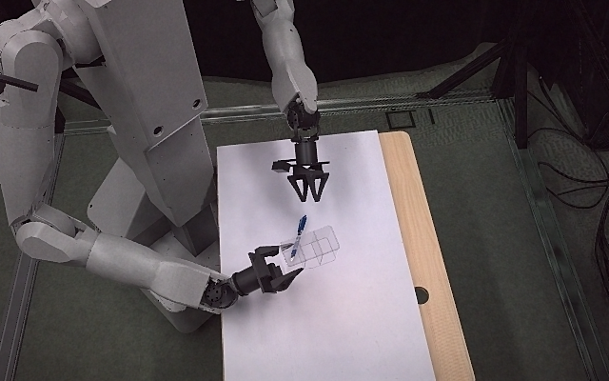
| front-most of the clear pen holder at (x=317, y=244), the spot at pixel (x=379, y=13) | clear pen holder at (x=317, y=244) |
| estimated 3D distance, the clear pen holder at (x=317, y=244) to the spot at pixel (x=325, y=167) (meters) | 0.5 |
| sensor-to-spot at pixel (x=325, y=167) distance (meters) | 1.8 |
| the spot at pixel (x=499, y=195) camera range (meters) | 2.5 |
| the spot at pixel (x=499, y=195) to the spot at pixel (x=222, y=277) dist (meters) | 1.4 |
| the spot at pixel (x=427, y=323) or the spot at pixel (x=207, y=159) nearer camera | spot at pixel (x=427, y=323) |
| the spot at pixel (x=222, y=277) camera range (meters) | 1.4 |
